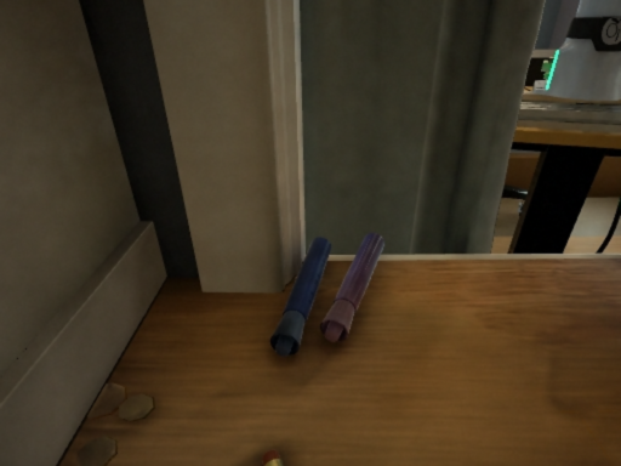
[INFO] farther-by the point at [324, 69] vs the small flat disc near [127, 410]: 15.8 cm
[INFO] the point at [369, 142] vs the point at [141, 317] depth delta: 15.5 cm
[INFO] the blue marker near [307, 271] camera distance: 26.9 cm
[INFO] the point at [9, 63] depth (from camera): 15.5 cm
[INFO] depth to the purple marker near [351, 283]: 25.6 cm
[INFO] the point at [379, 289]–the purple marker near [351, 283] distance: 3.4 cm
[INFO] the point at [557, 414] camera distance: 18.9 cm
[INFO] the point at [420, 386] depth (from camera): 20.4 cm
